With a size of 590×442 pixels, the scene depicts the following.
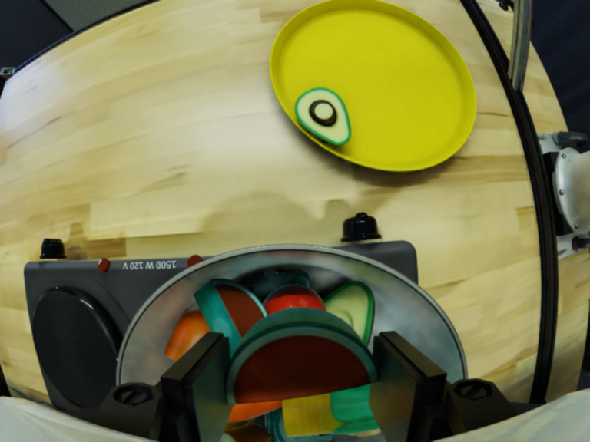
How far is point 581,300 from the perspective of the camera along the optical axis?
0.260 m

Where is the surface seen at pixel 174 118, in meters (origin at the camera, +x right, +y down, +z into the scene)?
(-0.139, -0.118, 0.284)

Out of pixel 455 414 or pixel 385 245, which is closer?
pixel 455 414

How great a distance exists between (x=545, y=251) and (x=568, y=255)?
6.2 centimetres

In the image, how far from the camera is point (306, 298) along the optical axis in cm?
15.6

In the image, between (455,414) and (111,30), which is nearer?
(455,414)

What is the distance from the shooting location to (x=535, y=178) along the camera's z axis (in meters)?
0.269

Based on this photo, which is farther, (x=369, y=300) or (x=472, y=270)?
(x=472, y=270)

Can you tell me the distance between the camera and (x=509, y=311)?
0.262 meters

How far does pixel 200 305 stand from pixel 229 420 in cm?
6.9

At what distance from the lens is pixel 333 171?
0.277m

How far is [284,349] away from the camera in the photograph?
0.076m

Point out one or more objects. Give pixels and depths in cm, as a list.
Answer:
- green avocado (323,123): 24.9 cm
- red toy food slice (333,354): 7.6 cm

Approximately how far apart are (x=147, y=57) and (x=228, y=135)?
7.27 inches

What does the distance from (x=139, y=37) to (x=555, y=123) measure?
2.161ft

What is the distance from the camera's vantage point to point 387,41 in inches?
11.37

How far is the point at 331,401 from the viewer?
13.0 cm

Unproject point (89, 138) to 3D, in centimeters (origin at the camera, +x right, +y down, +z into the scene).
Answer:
(-27.1, -10.9, 28.3)
